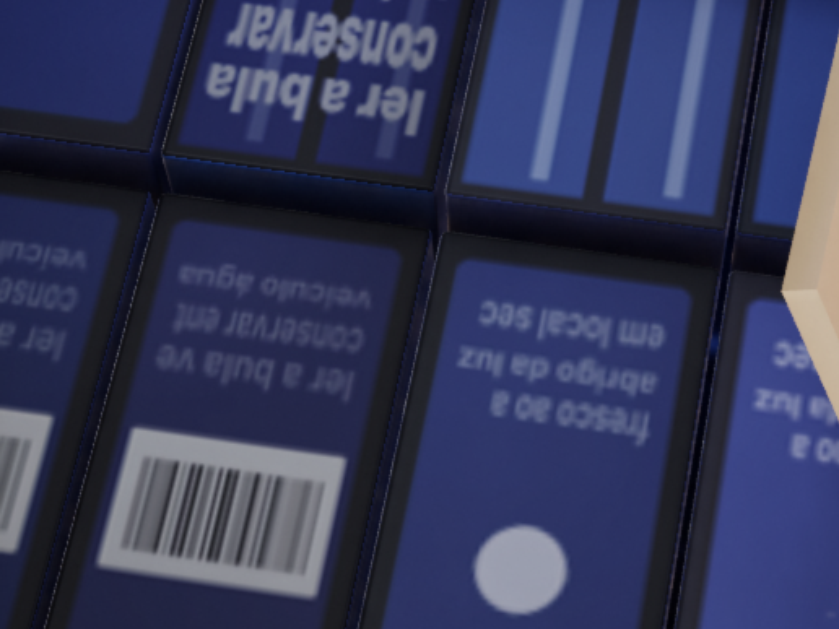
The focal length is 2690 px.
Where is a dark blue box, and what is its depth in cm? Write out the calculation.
Location: (493, 420)
Opposite edges: (397, 443), (687, 489)
Size in pixels = √((687 − 397)² + (489 − 443)²) = 294 px
Physical size ≈ 4.1 cm
Depth = focal length × physical size ÷ size in pixels = 2690 × 4.1 ÷ 294 = 37.5 cm
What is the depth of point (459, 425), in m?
0.379
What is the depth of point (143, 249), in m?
0.399
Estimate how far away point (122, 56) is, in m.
0.402
